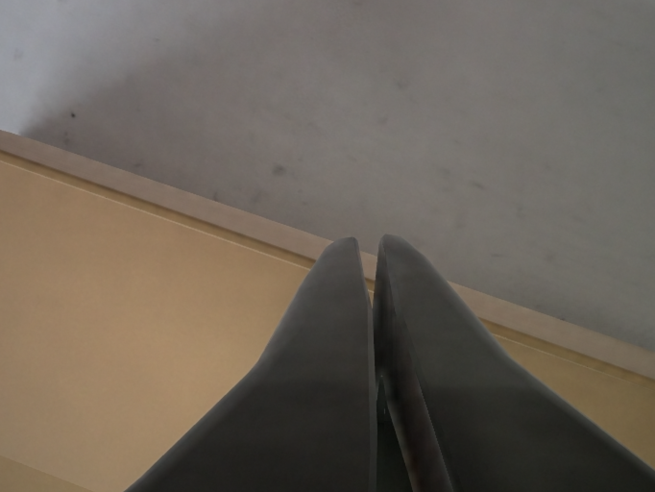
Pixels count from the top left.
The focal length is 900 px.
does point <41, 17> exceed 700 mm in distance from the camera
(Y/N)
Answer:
N
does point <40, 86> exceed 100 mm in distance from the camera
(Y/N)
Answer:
Y
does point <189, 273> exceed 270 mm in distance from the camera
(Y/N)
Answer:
N
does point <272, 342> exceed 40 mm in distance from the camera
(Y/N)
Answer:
Y
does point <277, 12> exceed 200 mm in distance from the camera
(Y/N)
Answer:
Y
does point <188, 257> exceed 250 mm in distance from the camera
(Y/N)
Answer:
N
